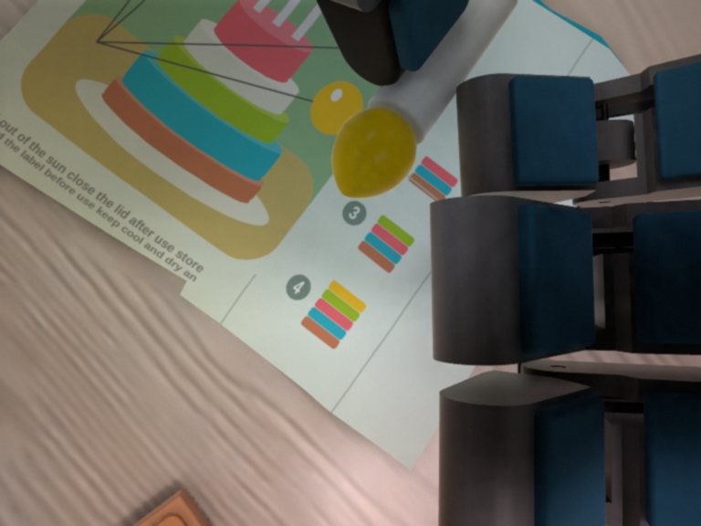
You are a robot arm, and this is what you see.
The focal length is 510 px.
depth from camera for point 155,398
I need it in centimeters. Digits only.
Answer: 20.3
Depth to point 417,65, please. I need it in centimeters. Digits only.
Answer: 9.9
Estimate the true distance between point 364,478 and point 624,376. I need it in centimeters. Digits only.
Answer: 14.6
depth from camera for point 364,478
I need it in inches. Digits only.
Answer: 8.3
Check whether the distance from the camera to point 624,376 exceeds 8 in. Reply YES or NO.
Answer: NO
